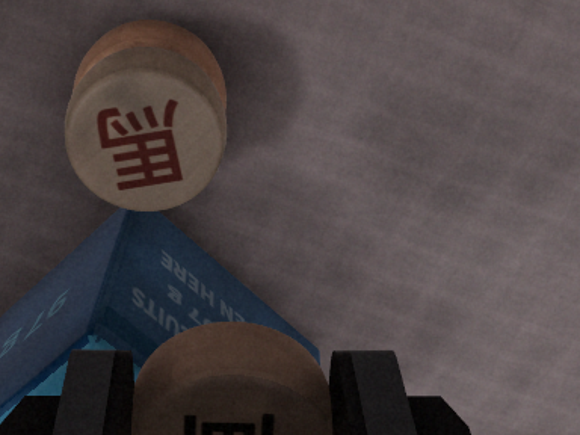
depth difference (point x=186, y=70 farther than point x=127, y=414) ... 0.040 m
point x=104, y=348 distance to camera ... 0.138 m
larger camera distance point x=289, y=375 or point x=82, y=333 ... point x=82, y=333
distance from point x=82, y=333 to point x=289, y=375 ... 0.040 m
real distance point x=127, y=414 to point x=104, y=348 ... 0.031 m
